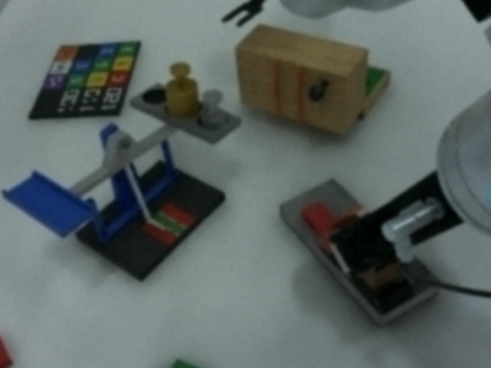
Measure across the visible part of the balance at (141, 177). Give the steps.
Real span ≈ 9.7 cm
Edges: (100, 136), (194, 230)
Apparent span = sqrt((194 - 100)^2 + (230 - 136)^2) = 133 px
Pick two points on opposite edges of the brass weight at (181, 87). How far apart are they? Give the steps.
Real span ≈ 4.0 cm
Edges: (180, 61), (184, 117)
Apparent span = sqrt((184 - 180)^2 + (117 - 61)^2) = 56 px
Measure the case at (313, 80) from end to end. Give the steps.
Real span ≈ 13.0 cm
Edges: (236, 61), (379, 97)
Apparent span = sqrt((379 - 236)^2 + (97 - 61)^2) = 147 px
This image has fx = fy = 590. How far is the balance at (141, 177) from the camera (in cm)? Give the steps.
Distance from the camera = focal length * real span / apparent span = 590 * 9.7 / 133 = 43.0 cm
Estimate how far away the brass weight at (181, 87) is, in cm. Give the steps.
Distance from the camera = focal length * real span / apparent span = 590 * 4.0 / 56 = 42.1 cm
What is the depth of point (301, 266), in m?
0.415
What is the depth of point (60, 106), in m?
0.569
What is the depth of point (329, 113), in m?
0.470
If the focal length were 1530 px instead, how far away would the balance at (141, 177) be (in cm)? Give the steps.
Distance from the camera = focal length * real span / apparent span = 1530 * 9.7 / 133 = 111.6 cm
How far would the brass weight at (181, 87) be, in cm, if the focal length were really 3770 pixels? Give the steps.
Distance from the camera = focal length * real span / apparent span = 3770 * 4.0 / 56 = 269.3 cm
